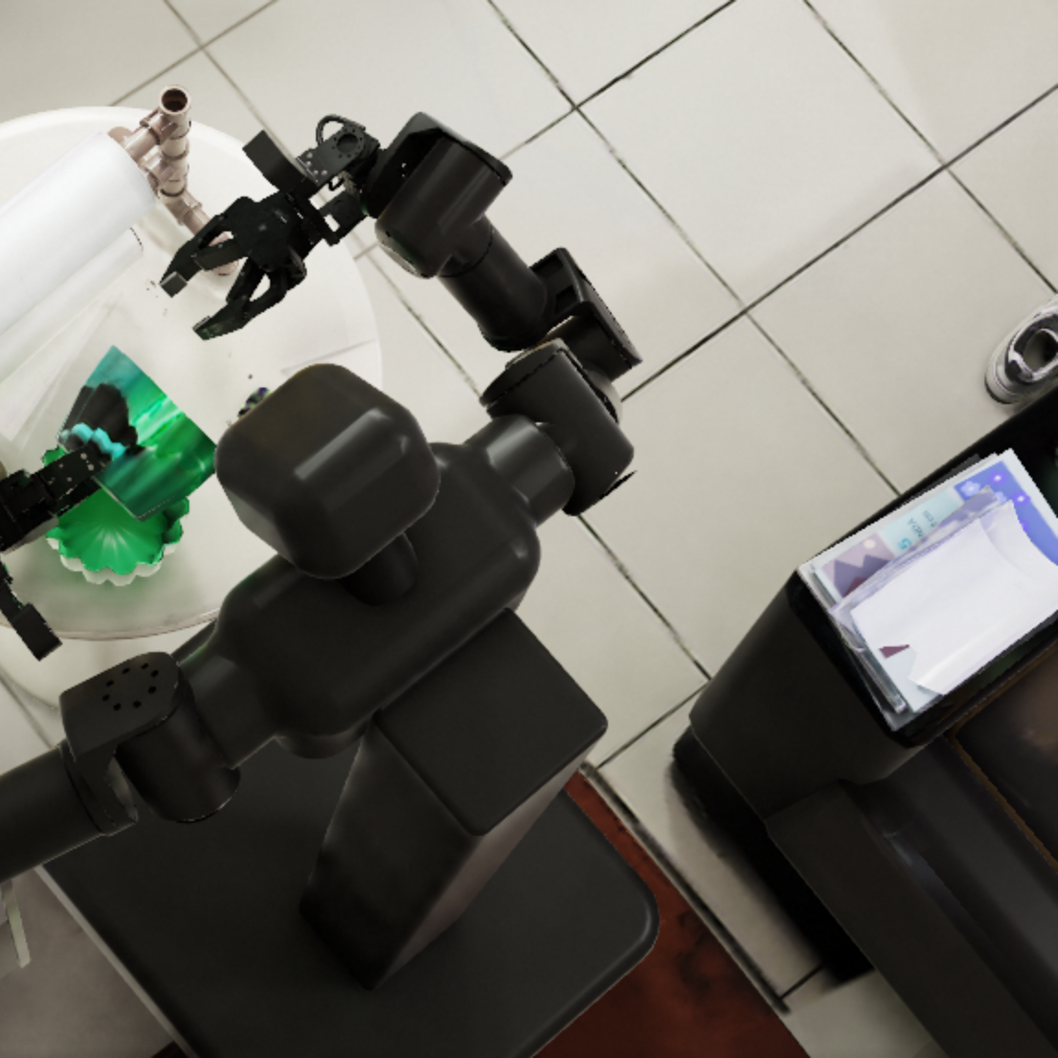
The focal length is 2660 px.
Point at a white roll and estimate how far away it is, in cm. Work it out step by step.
Pixel: (74, 217)
Opposite edges: (1, 202), (67, 281)
Size in pixels = √((67 - 1)² + (281 - 202)²) = 103 px
Actual size ≈ 9.9 cm
Depth = focal length × actual size / size in pixels = 2660 × 9.9 / 103 = 255.7 cm
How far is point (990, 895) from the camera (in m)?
3.223
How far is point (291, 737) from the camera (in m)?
2.285
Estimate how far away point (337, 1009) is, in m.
3.304
